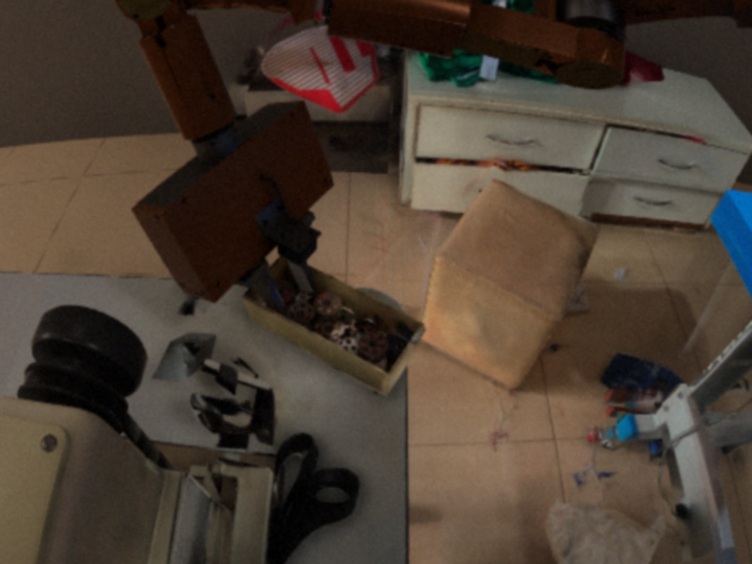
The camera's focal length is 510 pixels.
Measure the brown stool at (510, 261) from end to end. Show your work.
Actual size ≈ 45.4 cm
Endpoints: (461, 360), (542, 199)
Size in pixels = √((542 − 461)² + (360 − 199)²) = 180 px
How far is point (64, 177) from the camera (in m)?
1.756
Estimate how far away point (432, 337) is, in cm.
132.0
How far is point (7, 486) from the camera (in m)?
0.162
